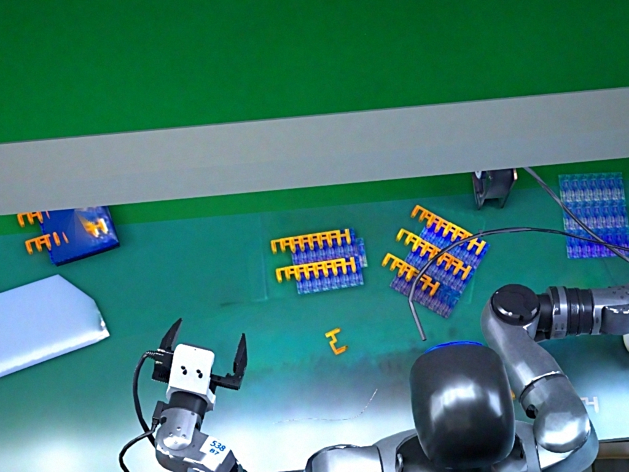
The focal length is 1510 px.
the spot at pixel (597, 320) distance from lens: 1.93 metres
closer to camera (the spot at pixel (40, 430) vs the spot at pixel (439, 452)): the spot at pixel (439, 452)
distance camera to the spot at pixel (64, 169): 1.37 metres
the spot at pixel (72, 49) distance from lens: 2.33 metres
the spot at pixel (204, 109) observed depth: 2.31 metres
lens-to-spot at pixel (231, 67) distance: 2.33 metres
